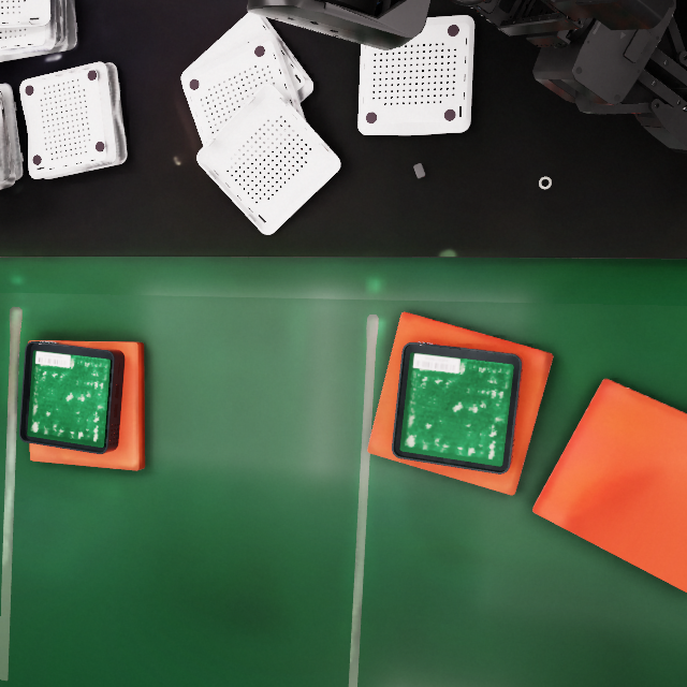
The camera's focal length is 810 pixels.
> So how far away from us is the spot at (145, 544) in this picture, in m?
0.815 m
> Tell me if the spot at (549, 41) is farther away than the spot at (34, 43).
nope
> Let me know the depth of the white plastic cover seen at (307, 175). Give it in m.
0.745 m
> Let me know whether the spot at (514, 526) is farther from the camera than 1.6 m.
nope
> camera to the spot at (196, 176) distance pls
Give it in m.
0.788 m
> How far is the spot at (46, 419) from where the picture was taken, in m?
0.810 m
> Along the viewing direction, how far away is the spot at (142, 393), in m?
0.806 m
